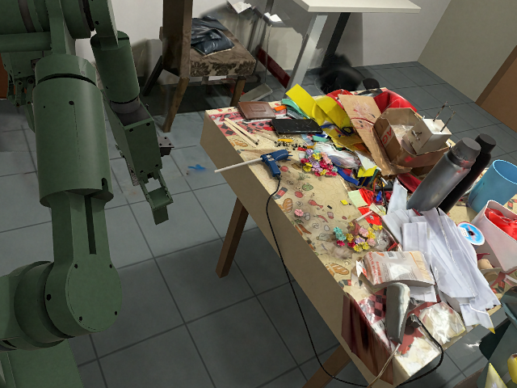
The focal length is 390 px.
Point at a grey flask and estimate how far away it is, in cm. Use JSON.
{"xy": [441, 177], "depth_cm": 99.0}
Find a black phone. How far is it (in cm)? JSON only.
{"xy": [279, 125], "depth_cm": 122.2}
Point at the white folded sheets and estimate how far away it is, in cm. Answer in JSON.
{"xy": [451, 280], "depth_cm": 88.7}
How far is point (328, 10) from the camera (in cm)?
218.2
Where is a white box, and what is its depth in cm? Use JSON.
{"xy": [417, 141], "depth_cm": 116.4}
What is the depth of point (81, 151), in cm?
34.8
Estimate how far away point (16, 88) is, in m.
0.723
